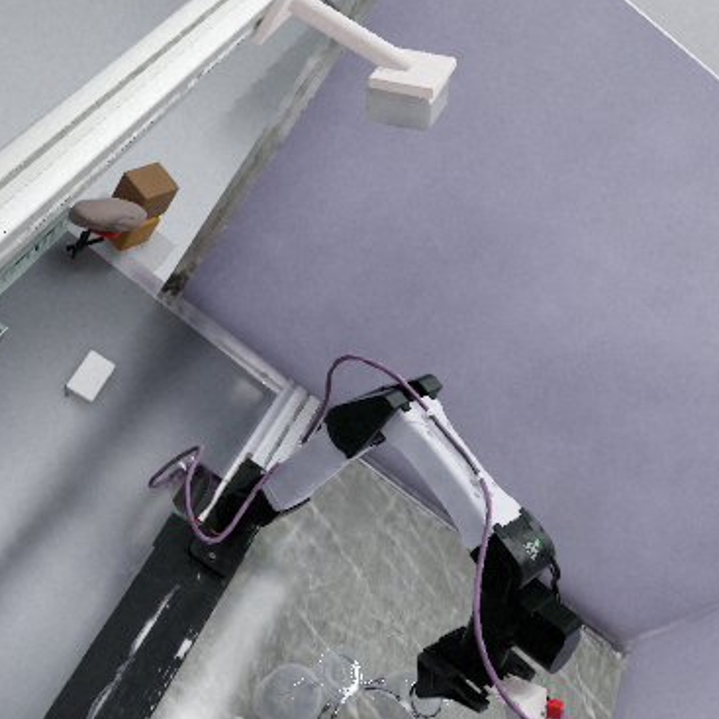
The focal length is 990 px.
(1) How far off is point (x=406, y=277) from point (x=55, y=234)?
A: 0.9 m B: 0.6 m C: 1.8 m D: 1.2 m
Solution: B
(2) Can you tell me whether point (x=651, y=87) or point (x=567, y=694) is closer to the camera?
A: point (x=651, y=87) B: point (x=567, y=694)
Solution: A
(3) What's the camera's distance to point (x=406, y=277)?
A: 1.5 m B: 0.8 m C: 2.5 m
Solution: A
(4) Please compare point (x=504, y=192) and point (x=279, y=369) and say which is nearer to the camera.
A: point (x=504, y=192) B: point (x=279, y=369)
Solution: A
